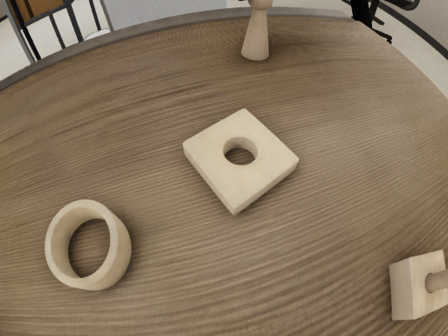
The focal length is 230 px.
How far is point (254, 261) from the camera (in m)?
0.097
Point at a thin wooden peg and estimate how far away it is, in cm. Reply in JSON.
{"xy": [436, 278], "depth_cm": 6.2}
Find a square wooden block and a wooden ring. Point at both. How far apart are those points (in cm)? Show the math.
Square wooden block: at (210, 144), depth ≈ 11.7 cm
Wooden ring: at (67, 218), depth ≈ 9.3 cm
Gap in the image plane ≈ 7.8 cm
Depth gap = 11.7 - 9.3 = 2.4 cm
Straight-line distance = sqrt(gap in the image plane^2 + depth gap^2) = sqrt(7.8^2 + 2.4^2) = 8.2 cm
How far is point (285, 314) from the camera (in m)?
0.084
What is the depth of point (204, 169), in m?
0.110
